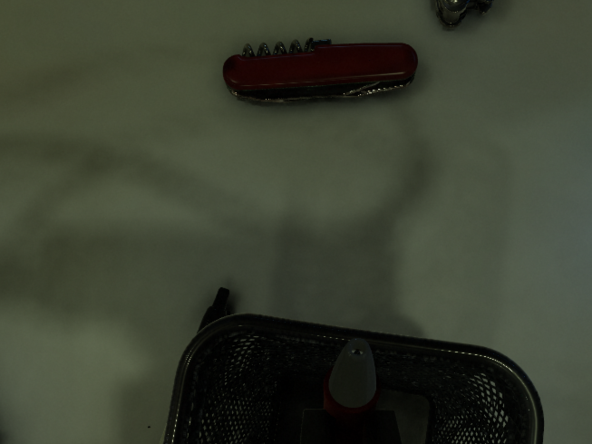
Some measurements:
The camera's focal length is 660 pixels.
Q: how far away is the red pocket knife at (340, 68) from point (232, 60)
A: Somewhere around 5.1 centimeters.
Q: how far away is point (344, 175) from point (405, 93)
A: Somewhere around 5.0 centimeters.
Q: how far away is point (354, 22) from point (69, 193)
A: Somewhere around 16.2 centimeters.
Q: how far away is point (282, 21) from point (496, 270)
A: Somewhere around 16.1 centimeters.
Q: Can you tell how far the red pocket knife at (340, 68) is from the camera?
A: 30.8 centimeters or so.
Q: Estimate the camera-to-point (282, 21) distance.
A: Its depth is about 33.4 centimeters.
